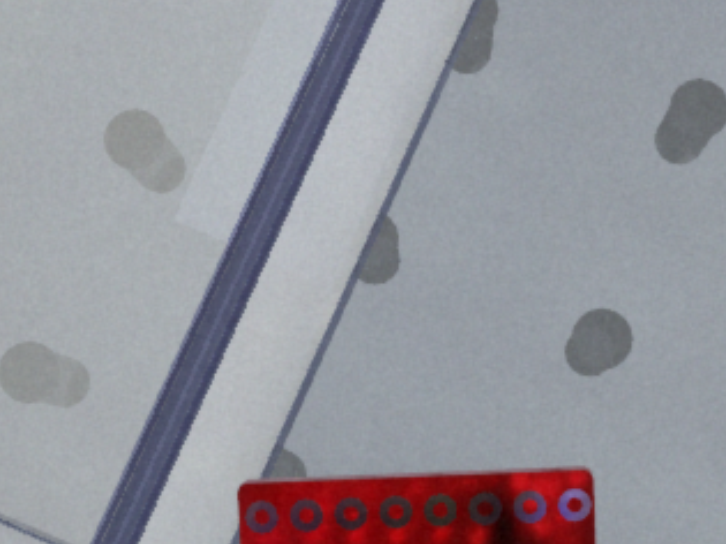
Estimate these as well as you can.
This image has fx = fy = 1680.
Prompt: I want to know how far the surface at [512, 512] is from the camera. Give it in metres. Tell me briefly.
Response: About 0.091 m from the camera.

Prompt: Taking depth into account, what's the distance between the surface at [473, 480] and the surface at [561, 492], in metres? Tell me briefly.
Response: They're about 0.005 m apart.

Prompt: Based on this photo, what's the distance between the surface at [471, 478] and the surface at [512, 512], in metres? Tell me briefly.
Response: About 0.003 m.

